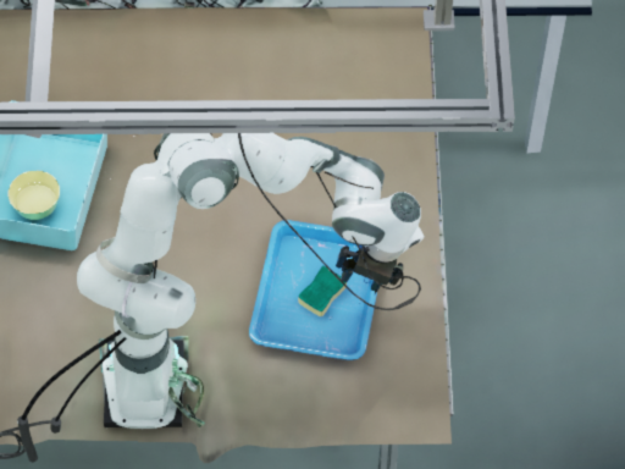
> Find the depth of the yellow bowl at (26, 191).
A: 2.52 metres
B: 4.62 metres
C: 1.37 metres
B
> Find the depth of the surface at (288, 389).
A: 8.15 metres
B: 4.37 metres
B
> Find the depth of the surface at (277, 323).
A: 1.05 metres
B: 4.46 metres
C: 2.17 metres
D: 0.51 metres
B
> Find the depth of the surface at (328, 67).
A: 4.83 metres
B: 10.25 metres
A
> Find the depth of the surface at (191, 304).
A: 4.06 metres
B: 2.57 metres
A
